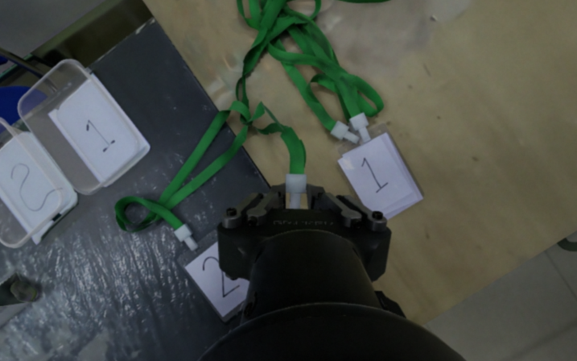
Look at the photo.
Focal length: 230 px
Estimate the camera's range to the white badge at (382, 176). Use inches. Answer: 12.5 in.
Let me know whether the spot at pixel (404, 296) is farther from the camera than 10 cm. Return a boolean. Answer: True
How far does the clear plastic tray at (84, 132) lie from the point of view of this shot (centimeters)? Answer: 34.7 cm.
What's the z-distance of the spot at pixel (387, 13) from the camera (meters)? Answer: 0.320 m.
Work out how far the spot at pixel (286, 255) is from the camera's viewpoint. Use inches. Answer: 3.1 in.
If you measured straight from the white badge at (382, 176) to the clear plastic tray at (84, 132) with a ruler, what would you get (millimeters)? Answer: 454 mm.
